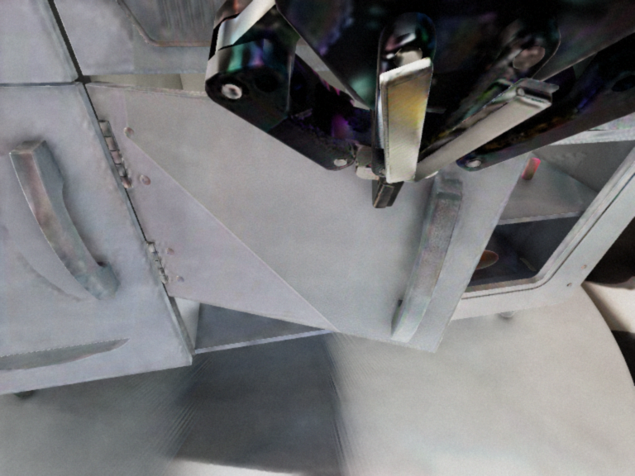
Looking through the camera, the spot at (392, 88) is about 2.7 inches away.
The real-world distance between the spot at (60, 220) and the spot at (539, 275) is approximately 19.0 inches.
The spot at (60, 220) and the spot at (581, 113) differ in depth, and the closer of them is the spot at (581, 113).
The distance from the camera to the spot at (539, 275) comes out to 15.8 inches.
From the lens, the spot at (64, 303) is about 10.8 inches away.
